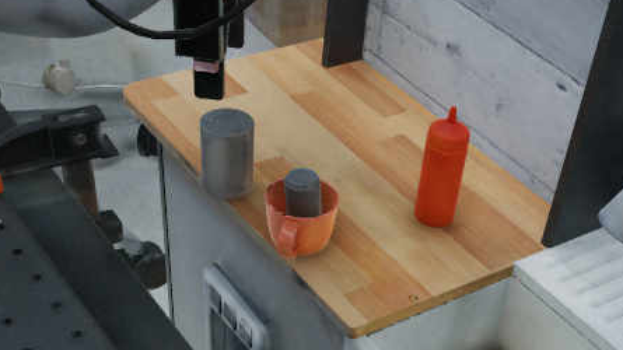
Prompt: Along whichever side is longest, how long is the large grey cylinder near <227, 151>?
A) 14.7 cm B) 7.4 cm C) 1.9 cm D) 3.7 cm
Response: B

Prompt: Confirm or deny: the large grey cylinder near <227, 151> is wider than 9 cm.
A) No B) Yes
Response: A

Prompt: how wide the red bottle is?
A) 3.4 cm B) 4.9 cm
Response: A

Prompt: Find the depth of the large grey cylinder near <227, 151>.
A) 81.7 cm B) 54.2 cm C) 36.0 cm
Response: A

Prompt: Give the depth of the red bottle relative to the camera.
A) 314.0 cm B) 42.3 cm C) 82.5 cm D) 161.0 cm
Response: C

